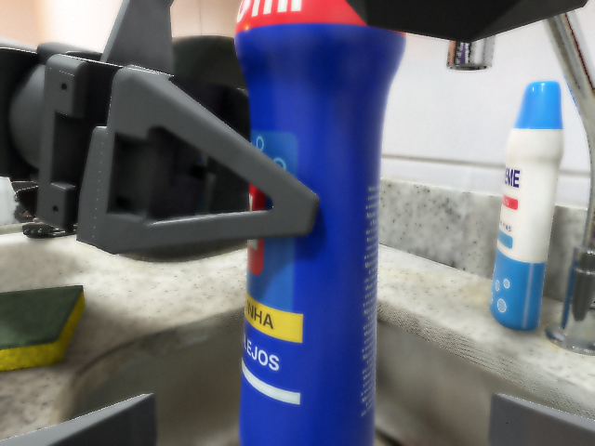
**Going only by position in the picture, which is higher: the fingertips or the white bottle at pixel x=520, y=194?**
The white bottle at pixel x=520, y=194 is higher in the picture.

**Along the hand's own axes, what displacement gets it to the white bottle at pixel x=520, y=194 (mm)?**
Measured from the fingertips in the end effector's frame, the white bottle at pixel x=520, y=194 lies 174 mm to the right, 38 mm up and 239 mm forward.

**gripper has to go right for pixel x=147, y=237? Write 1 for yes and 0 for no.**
0

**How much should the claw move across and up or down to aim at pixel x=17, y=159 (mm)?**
Adjust 138 mm to the left and 68 mm up.

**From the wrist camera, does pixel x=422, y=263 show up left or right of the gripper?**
From what I can see, right.

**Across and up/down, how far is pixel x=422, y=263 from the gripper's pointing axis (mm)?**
The alignment correction needed for pixel x=422, y=263 in the gripper frame is 152 mm to the right and 66 mm down.

